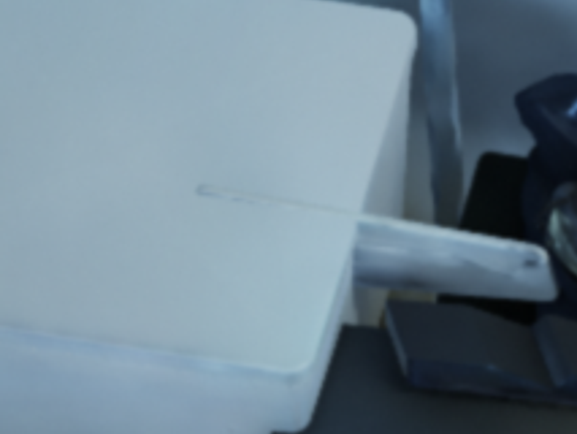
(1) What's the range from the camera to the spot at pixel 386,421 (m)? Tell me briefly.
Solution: Looks like 4.48 meters.
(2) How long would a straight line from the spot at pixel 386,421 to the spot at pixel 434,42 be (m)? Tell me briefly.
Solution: Best guess: 0.34 meters.
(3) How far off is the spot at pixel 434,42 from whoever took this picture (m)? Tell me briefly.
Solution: That's 4.65 meters.
